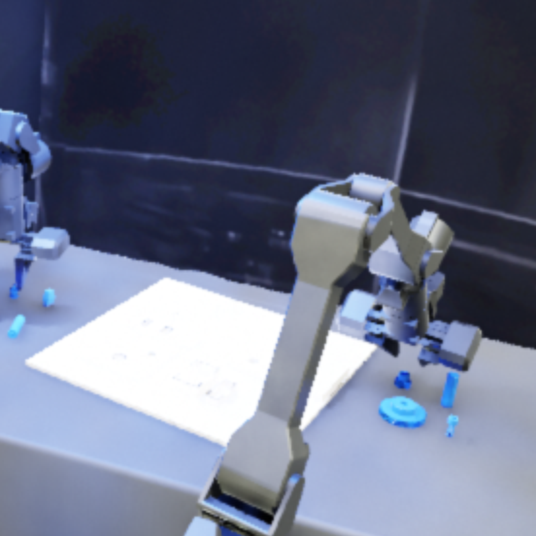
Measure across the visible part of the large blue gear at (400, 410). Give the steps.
Physical size ≈ 6.1 cm
Edge pixels: (380, 404), (425, 419)
Size in the image = √((425 − 380)² + (419 − 404)²) = 47 px
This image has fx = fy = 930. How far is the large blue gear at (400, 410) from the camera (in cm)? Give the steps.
Depth = focal length × physical size ÷ size in the image = 930 × 6.1 ÷ 47 = 120.7 cm
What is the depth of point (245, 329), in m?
1.46
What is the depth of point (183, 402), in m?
1.24
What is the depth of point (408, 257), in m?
1.09
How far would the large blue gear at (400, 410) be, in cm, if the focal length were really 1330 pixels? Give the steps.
Depth = focal length × physical size ÷ size in the image = 1330 × 6.1 ÷ 47 = 172.6 cm
